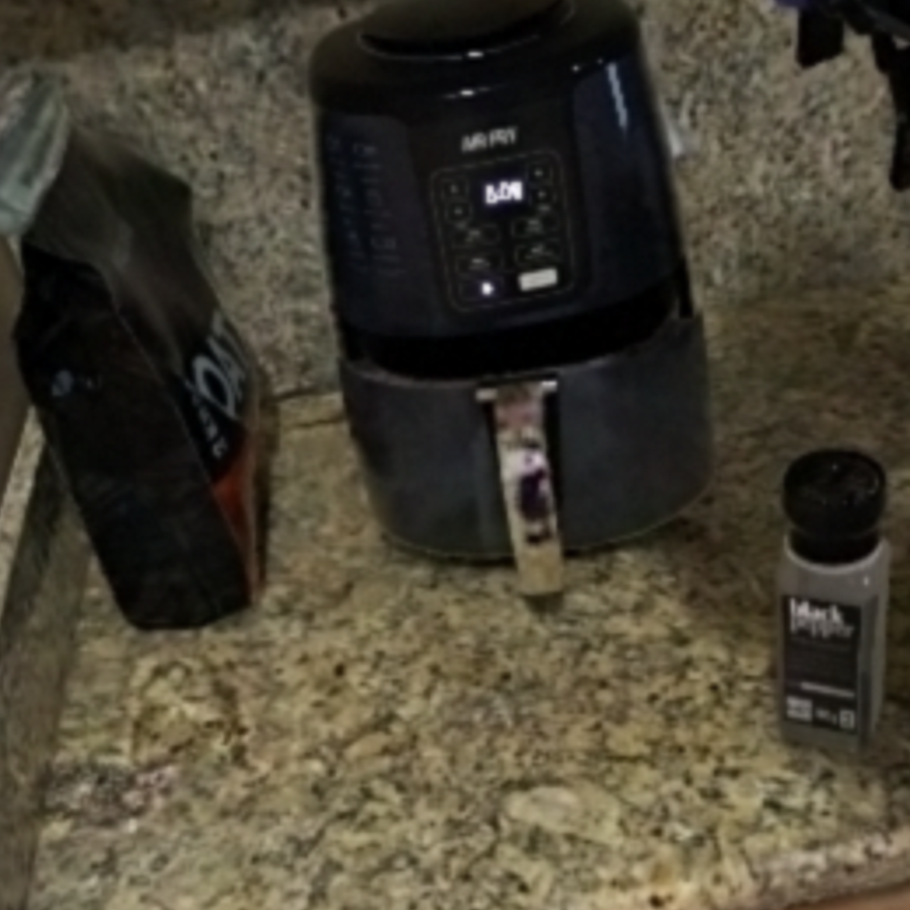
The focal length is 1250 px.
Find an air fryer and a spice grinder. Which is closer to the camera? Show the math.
Air fryer: at (463, 176), depth ~ 76.8 cm
Spice grinder: at (817, 684), depth ~ 68.6 cm
Compare the depths: 68.6 < 76.8
Closer to the camera: spice grinder
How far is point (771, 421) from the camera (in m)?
0.988
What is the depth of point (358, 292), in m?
0.834
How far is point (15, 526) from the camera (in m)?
0.843
